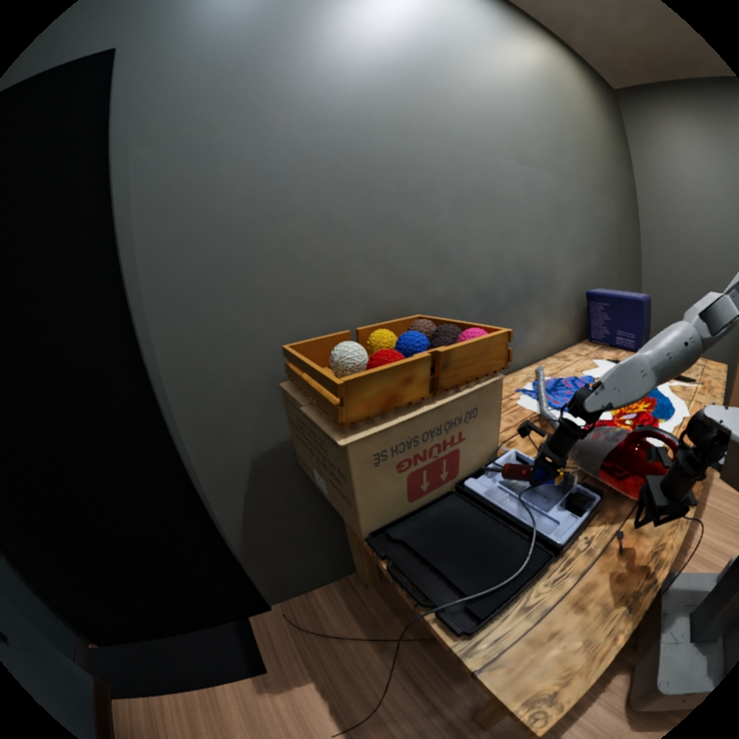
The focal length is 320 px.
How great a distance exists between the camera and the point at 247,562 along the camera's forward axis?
1.01 m

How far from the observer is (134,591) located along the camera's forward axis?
2.543ft

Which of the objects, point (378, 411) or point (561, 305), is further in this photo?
point (561, 305)

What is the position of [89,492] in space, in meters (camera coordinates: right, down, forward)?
(-0.846, 0.370, 0.669)

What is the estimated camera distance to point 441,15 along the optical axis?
2.672ft

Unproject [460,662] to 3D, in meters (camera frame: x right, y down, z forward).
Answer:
(0.143, 0.462, 0.349)

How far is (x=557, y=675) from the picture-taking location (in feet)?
0.88

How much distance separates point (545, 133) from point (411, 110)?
945mm

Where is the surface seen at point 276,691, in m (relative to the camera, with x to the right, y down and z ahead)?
(-0.332, 1.150, 0.714)

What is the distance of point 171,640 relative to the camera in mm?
853

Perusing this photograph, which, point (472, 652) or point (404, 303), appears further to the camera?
point (404, 303)

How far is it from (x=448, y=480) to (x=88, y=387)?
38.16 inches

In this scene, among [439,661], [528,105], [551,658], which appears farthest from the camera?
[528,105]

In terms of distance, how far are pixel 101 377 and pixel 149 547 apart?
58.7 centimetres

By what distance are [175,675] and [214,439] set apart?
1.06m

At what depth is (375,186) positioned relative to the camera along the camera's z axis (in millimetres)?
921

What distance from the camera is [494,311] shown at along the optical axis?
4.241 ft

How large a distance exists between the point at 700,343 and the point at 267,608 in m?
1.69

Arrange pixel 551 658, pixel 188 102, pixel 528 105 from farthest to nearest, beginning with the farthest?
pixel 528 105 > pixel 188 102 > pixel 551 658

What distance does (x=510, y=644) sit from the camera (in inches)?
13.80

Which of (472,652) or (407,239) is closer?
(472,652)

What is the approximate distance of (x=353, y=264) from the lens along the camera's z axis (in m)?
0.95

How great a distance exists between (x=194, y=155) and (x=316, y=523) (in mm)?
1273
